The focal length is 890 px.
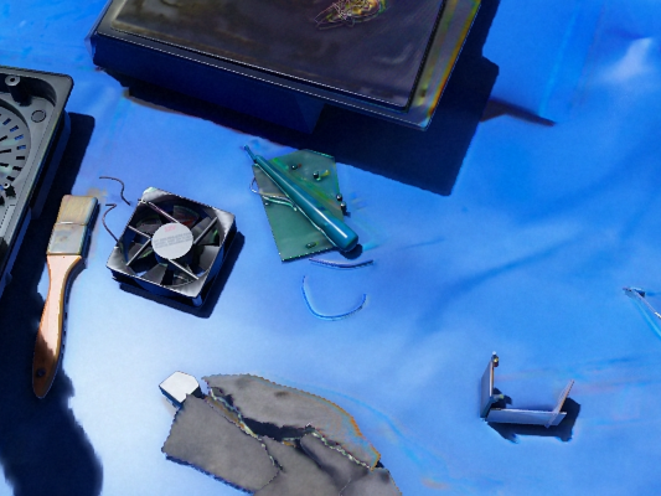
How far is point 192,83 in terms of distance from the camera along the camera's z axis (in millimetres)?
779

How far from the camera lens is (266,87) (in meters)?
0.740

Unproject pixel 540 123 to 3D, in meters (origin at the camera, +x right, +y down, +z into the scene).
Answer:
(0.185, -0.110, 0.790)

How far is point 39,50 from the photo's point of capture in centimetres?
82.6

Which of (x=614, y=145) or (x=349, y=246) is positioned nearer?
(x=349, y=246)

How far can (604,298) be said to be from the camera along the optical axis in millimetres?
713

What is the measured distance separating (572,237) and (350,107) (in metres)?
0.213

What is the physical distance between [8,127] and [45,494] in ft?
1.060

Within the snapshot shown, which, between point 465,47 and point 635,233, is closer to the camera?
point 635,233

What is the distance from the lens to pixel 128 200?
0.752 meters

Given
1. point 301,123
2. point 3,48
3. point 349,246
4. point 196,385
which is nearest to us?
point 196,385

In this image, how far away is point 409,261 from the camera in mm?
727

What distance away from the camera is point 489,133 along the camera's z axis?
0.785 metres

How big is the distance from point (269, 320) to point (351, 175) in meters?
0.150

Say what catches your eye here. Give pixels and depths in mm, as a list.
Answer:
- teal rod [306,202]: 733 mm
- grey rag [328,456]: 628 mm
- small block [175,388]: 657 mm
- black cooling fan [186,284]: 689 mm
- grey metal bracket [547,416]: 645 mm
- green circuit board [280,208]: 744 mm

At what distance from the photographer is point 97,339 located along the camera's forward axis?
69.4 cm

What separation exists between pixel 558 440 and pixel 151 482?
299 mm

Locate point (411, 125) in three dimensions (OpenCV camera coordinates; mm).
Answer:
(63, -96, 701)
